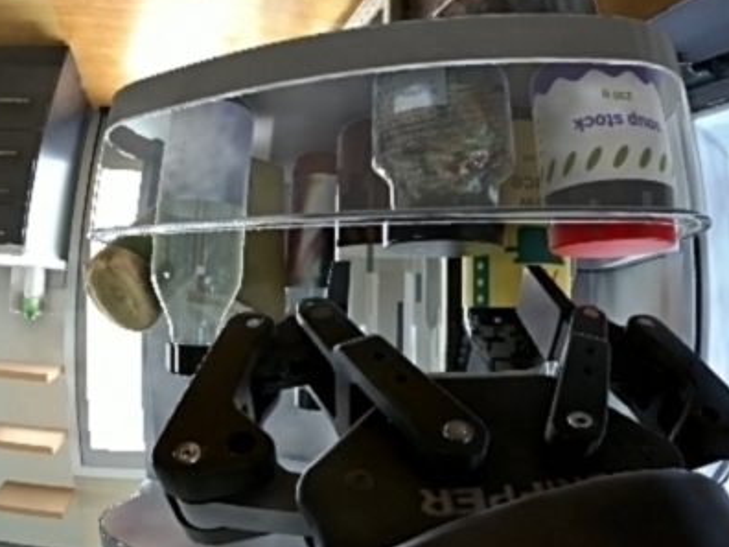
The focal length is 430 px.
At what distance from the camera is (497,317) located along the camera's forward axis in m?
0.217

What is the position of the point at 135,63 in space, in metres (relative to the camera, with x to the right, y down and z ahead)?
(-1.025, -0.936, 1.556)

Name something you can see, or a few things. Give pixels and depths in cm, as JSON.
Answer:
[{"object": "clear bottle", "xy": [188, 267], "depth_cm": 20.2}]

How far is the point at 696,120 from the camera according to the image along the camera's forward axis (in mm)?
279

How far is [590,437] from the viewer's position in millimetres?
69

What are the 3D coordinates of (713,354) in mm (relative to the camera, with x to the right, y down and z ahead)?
(293, 69, 270)

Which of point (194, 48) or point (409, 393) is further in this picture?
point (194, 48)

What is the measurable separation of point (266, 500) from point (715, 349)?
1.231ft

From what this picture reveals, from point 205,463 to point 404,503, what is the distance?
3.6 centimetres

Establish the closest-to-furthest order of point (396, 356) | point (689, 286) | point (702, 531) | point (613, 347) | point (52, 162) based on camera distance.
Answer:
point (702, 531)
point (396, 356)
point (613, 347)
point (689, 286)
point (52, 162)

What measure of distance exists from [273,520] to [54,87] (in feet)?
6.301

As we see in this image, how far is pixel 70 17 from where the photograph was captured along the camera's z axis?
114.7cm

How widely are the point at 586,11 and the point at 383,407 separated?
717 millimetres

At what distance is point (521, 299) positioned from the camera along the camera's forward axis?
0.533ft

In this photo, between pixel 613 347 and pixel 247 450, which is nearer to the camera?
pixel 247 450

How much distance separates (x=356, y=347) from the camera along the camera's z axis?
9.7 centimetres

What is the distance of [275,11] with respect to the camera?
1314 mm

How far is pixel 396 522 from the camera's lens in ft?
0.202
